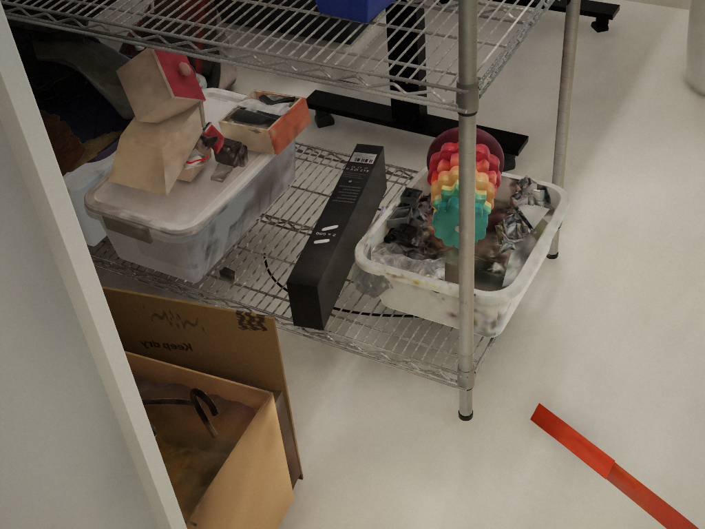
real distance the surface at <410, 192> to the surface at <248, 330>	2 ft
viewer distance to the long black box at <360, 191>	6 ft
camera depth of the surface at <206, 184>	6 ft
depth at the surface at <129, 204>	6 ft
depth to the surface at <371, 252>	6 ft
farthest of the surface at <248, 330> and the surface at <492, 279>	the surface at <492, 279>
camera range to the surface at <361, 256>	6 ft
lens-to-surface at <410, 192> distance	6 ft
